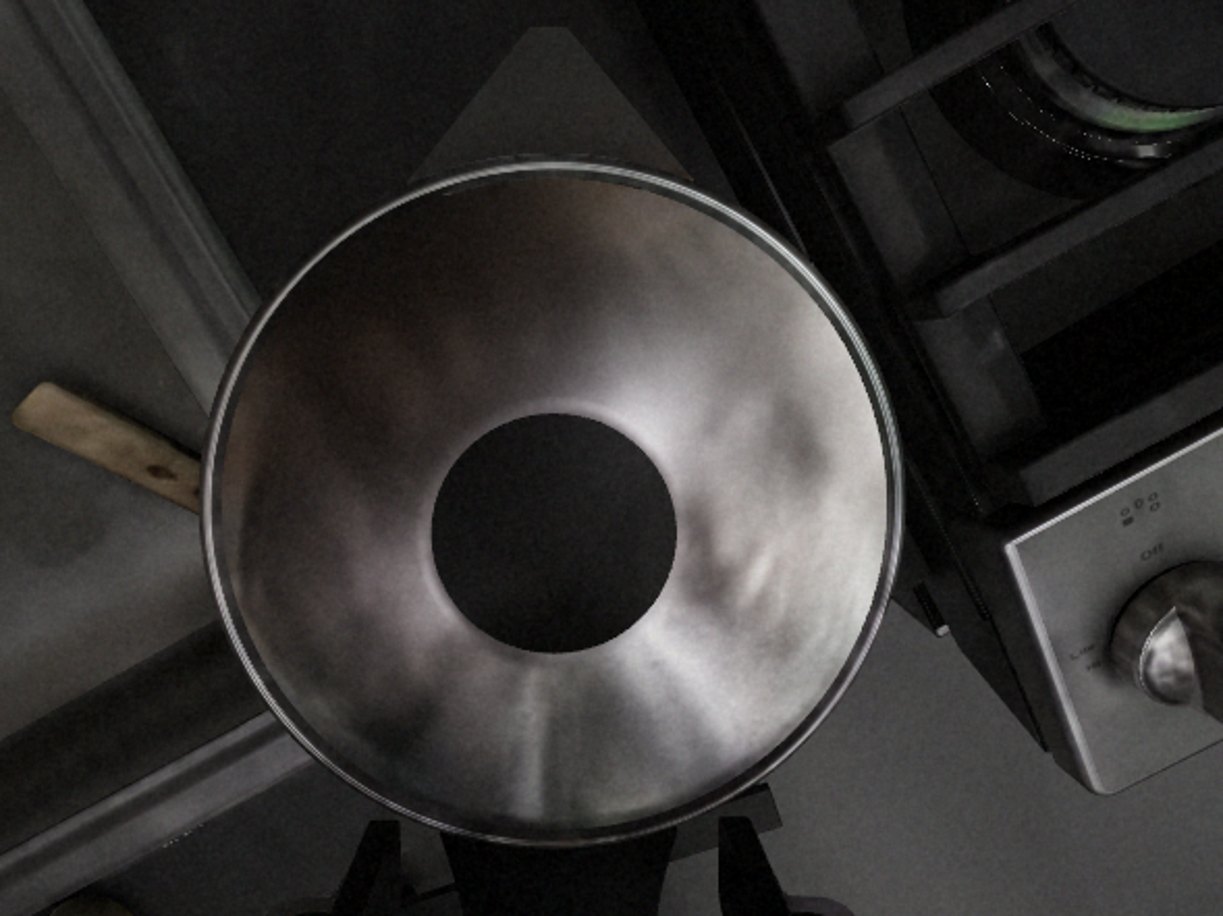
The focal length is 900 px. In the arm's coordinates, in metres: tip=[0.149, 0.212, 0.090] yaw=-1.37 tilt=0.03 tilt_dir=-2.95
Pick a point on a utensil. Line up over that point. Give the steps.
Utensil: pixel (142, 449)
Spot straight below the gripper: (559, 819)
Offset right in the image ≈ -0.223 m
Offset up in the image ≈ 0.051 m
Image right, in the arm's axes = (cos(yaw), sin(yaw)) = (cos(-1.37), sin(-1.37)) = (0.199, -0.980)
Image up, in the arm's axes = (-sin(yaw), cos(yaw)) = (0.980, 0.199)
Move = offset right · image right + offset up · image up = -0.223 · (0.199, -0.980) + 0.051 · (0.980, 0.199) = (0.006, 0.229) m
Goal = tip + move = (0.149, 0.212) + (0.006, 0.229) = (0.155, 0.441) m
Length of the move = √(0.006² + 0.229²) = 0.229 m
Lined up already (within 0.02 m)? 0.229 ≥ 0.02, so no
